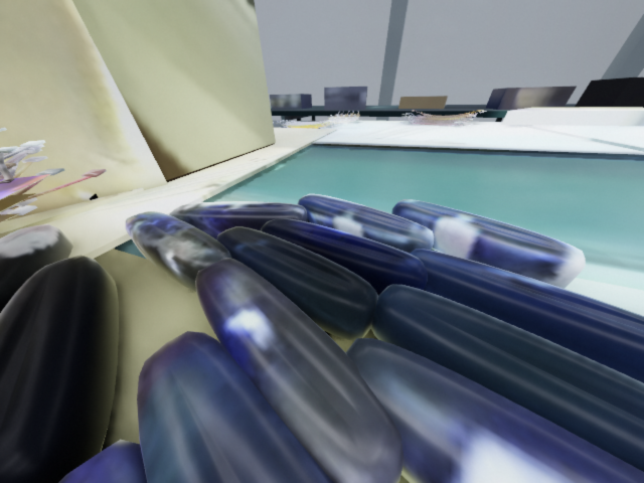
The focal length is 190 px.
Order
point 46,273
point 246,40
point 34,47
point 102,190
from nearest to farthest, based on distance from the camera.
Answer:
point 46,273, point 34,47, point 102,190, point 246,40

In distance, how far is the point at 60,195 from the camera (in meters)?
0.180

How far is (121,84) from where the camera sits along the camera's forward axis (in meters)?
0.186

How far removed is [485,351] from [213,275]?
10.7 cm

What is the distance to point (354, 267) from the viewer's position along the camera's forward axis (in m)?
0.097

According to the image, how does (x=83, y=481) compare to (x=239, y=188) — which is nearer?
(x=83, y=481)

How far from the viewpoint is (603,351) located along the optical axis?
65mm

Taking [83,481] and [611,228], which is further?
[611,228]

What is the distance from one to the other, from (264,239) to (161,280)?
0.230 feet

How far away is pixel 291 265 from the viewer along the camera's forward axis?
92mm

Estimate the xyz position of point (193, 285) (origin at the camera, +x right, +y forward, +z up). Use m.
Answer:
(-0.068, 0.101, -0.023)

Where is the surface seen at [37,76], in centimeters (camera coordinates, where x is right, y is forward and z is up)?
(-22.6, 15.2, 13.1)

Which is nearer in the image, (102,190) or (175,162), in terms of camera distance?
(102,190)

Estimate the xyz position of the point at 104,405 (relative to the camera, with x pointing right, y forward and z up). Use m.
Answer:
(-0.073, 0.064, -0.055)

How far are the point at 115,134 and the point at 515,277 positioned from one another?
338mm

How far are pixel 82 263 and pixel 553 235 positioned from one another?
0.323 meters

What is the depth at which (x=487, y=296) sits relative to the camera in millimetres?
81

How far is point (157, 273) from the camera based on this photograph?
122 millimetres

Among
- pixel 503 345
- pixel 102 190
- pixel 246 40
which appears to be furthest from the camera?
pixel 246 40

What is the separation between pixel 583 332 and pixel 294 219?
0.137 meters

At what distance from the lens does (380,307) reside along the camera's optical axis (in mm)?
77

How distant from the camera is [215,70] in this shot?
0.273 meters

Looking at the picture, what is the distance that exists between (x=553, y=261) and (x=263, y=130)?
44.4 centimetres
